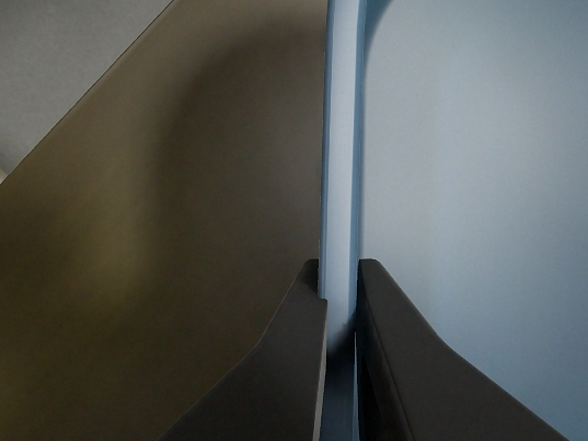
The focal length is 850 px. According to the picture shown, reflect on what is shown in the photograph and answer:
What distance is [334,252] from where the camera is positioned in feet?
0.366

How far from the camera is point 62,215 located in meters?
0.271

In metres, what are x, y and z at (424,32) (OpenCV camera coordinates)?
(0.027, -0.039, 0.177)

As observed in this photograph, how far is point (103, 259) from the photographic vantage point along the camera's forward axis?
27.2 centimetres

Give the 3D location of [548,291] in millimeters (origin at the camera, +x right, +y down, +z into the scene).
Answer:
(54, 15, 180)

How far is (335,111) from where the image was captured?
4.37 inches

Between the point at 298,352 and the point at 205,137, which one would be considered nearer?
the point at 298,352

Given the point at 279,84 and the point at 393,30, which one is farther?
the point at 279,84

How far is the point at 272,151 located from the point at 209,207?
27 mm

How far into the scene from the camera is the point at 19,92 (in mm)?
794

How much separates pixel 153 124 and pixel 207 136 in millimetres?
17

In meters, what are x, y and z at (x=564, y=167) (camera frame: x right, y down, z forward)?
(0.057, -0.011, 0.180)

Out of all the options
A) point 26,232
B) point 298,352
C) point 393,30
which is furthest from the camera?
point 26,232

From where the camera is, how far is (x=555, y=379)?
0.181 metres

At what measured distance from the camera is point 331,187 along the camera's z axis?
0.365 ft

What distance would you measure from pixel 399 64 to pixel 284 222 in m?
0.108

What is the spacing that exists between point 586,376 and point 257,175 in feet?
0.423

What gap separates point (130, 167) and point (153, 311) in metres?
0.046

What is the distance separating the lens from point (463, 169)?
7.02 inches

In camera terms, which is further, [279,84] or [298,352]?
[279,84]

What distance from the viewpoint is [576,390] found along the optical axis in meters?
0.182

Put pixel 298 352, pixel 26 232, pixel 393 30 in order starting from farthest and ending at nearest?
pixel 26 232 > pixel 393 30 > pixel 298 352

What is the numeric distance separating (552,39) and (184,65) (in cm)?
13.0
